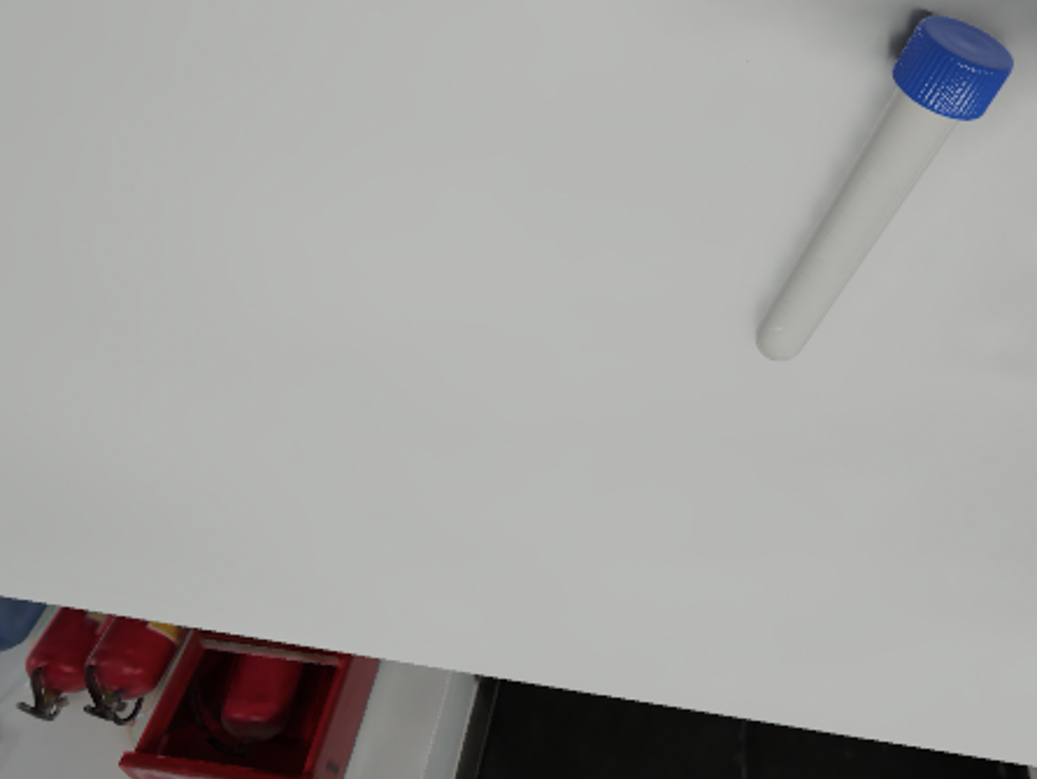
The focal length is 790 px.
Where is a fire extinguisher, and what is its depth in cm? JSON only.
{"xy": [129, 649], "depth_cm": 155.3}
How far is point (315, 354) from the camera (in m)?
0.277
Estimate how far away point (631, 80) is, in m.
0.190
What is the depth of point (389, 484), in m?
0.330
